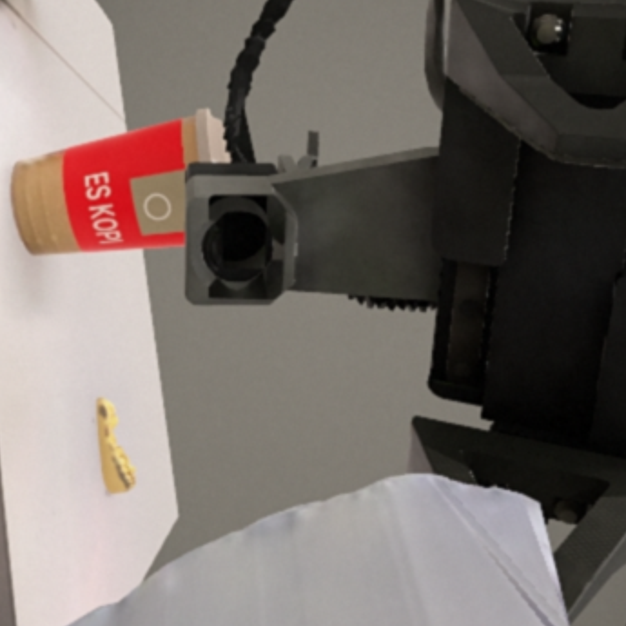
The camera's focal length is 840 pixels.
Relative to the camera, the spot at [100, 184] sits at a depth of 47 cm.
The depth of the yellow denture arch near [111, 459] is 61 cm.
The spot at [525, 354] is at a depth of 25 cm.
From where the picture was taken, the spot at [561, 205] is about 23 cm away.
From the viewpoint of this photo, the spot at [371, 282] is 26 cm away.
The segment joining the yellow denture arch near [111, 459] and the spot at [100, 184] has a length of 23 cm.
The spot at [438, 195] has a depth from the camera of 23 cm.
The spot at [543, 352] has a depth from the camera of 24 cm.
